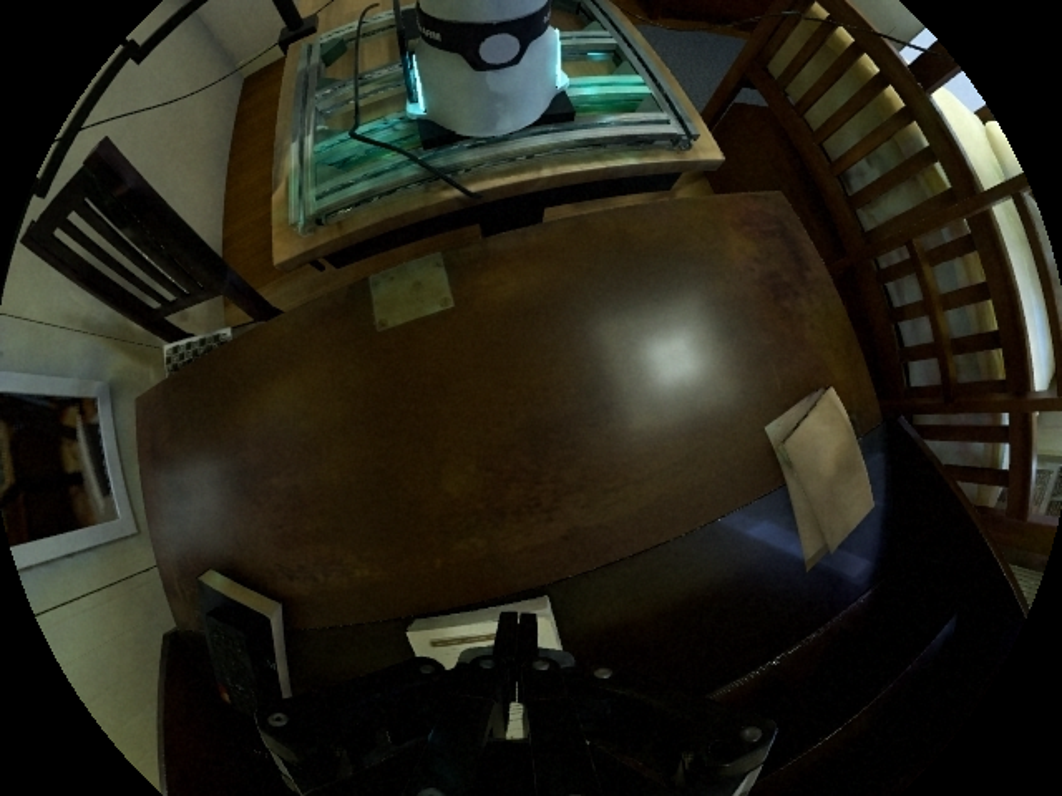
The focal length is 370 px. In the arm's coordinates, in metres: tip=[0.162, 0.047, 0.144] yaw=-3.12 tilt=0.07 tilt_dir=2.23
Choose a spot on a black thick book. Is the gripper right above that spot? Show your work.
Black thick book: pixel (226, 596)
Going straight down, the gripper lands at: (517, 523)
Gap right in the image ≈ -0.296 m
Gap up in the image ≈ -0.094 m
Image right, in the arm's axes = (cos(yaw), sin(yaw)) = (cos(-3.12), sin(-3.12)) = (-1.000, -0.022)
Image up, in the arm's axes = (-sin(yaw), cos(yaw)) = (0.022, -1.000)
Move = gap right × image right + gap up × image up = -0.296 × (-1.000, -0.022) + (-0.094) × (0.022, -1.000) = (0.294, 0.101) m
New position = tip + move = (0.162, 0.047) + (0.294, 0.101) = (0.456, 0.148) m
Length of the move = √(0.294² + 0.101²) = 0.311 m
Lined up (within 0.02 m)? 0.311 ≥ 0.02, so no
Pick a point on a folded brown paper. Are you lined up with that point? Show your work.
Folded brown paper: pixel (808, 460)
Going straight down, the gripper lands at: (517, 523)
Gap right in the image ≈ 0.292 m
Gap up in the image ≈ 0.042 m
Image right, in the arm's axes = (cos(yaw), sin(yaw)) = (cos(-3.12), sin(-3.12)) = (-1.000, -0.022)
Image up, in the arm's axes = (-sin(yaw), cos(yaw)) = (0.022, -1.000)
Move = gap right × image right + gap up × image up = 0.292 × (-1.000, -0.022) + 0.042 × (0.022, -1.000) = (-0.291, -0.048) m
New position = tip + move = (0.162, 0.047) + (-0.291, -0.048) = (-0.129, -0.001) m
Length of the move = √((-0.291)² + (-0.048)²) = 0.295 m
Lined up (within 0.02 m)? 0.295 ≥ 0.02, so no
